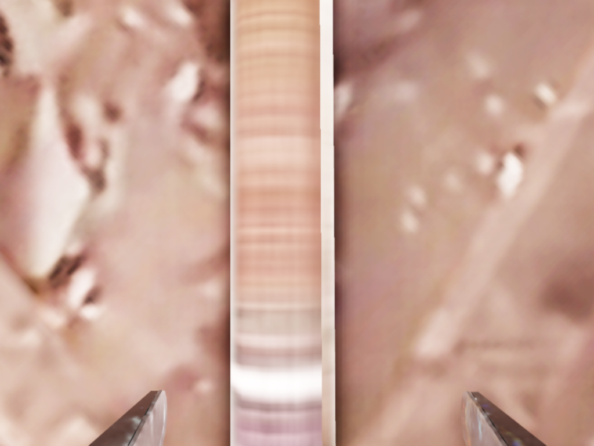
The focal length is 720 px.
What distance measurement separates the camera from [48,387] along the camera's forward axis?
15.9cm

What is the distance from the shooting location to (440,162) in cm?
16.2

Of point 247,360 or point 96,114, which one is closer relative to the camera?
point 247,360

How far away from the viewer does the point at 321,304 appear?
0.464ft

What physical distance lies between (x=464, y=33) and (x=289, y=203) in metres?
0.061

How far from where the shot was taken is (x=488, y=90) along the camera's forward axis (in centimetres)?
16.2

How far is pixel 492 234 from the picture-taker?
0.529 feet

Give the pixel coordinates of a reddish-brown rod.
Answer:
(292, 193)

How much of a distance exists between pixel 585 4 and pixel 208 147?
92 mm

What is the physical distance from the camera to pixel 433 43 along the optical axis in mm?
163

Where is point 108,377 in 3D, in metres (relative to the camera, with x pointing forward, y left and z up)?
(0.160, 0.042, -0.034)

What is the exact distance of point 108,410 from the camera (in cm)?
15.9

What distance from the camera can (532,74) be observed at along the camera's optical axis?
16.3 centimetres

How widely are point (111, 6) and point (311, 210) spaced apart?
0.225 feet

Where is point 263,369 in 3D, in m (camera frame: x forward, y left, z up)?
(0.139, 0.007, -0.028)

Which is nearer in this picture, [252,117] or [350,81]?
[252,117]

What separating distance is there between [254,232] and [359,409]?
1.94 inches
